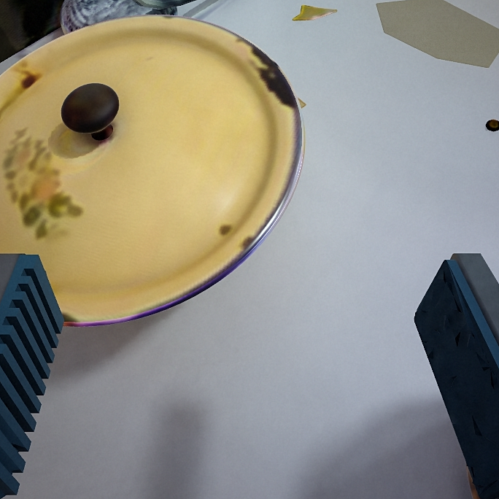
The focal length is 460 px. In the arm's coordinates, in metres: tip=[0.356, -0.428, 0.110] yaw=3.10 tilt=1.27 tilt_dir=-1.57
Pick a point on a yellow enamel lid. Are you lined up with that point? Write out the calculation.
Yellow enamel lid: at (83, 162)
Going straight down, the gripper lands at: (261, 383)
Offset right in the image ≈ -0.061 m
Offset up in the image ≈ 0.069 m
Image right, in the arm's axes = (cos(yaw), sin(yaw)) = (cos(3.10), sin(3.10)) = (-0.999, 0.042)
Image up, in the arm's axes = (-sin(yaw), cos(yaw)) = (-0.042, -0.999)
Move = offset right · image right + offset up · image up = -0.061 · (-0.999, 0.042) + 0.069 · (-0.042, -0.999) = (0.058, -0.071) m
New position = tip + move = (0.356, -0.428) + (0.058, -0.071) = (0.414, -0.499) m
Length of the move = √(0.058² + (-0.071)²) = 0.092 m
Lined up (within 0.02 m)? 0.092 ≥ 0.02, so no
